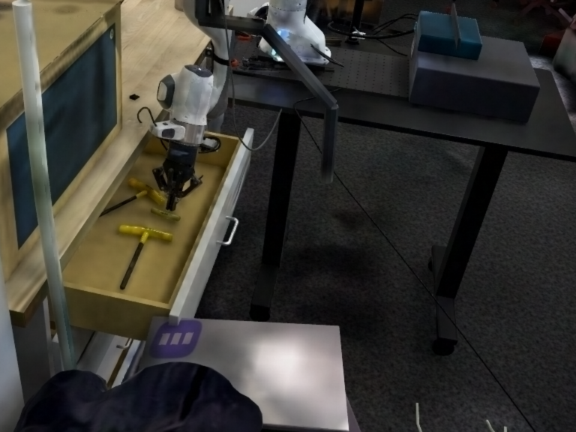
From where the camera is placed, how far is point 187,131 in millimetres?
1586

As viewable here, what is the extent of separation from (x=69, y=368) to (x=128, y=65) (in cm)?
100.6

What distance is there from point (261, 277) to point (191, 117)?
3.247ft

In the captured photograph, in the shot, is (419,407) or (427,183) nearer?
(419,407)

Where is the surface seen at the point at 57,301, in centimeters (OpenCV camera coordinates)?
(-41.9, 15.6, 120.0)

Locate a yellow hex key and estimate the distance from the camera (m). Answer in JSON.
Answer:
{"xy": [142, 231], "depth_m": 1.593}

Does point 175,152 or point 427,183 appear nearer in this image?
point 175,152

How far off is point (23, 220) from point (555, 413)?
6.063 ft

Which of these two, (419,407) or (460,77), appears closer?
(460,77)

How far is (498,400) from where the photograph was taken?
228.1cm

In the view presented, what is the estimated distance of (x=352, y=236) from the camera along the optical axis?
113.84 inches

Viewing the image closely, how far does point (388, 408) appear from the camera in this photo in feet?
7.184

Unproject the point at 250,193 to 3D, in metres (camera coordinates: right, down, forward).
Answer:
(-0.172, -0.100, 3.044)

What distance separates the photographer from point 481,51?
6.698ft

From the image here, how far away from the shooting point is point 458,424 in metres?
2.180

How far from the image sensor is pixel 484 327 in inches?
100.63

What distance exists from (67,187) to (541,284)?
209.1cm

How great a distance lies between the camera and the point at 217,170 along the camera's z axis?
1882mm
